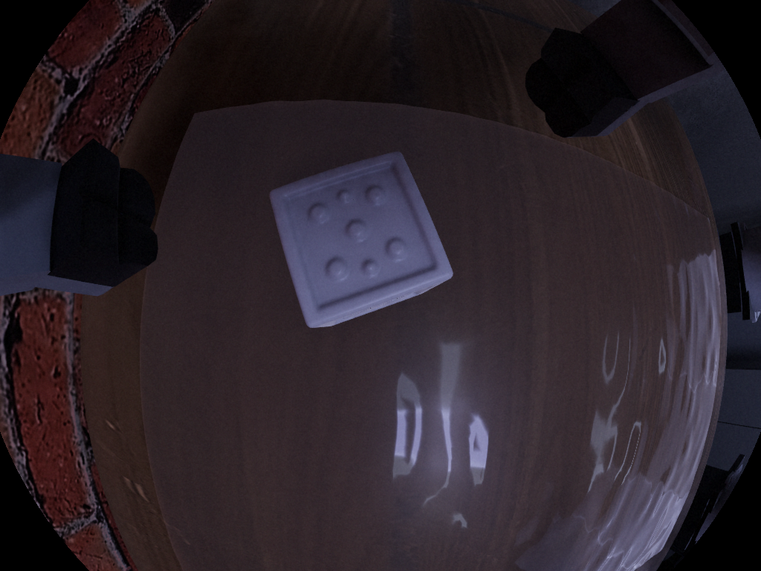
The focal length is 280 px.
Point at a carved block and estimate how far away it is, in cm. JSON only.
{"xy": [356, 260], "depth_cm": 9.3}
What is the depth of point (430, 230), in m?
0.09
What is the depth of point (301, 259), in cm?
9.1
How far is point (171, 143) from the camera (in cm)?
15.1
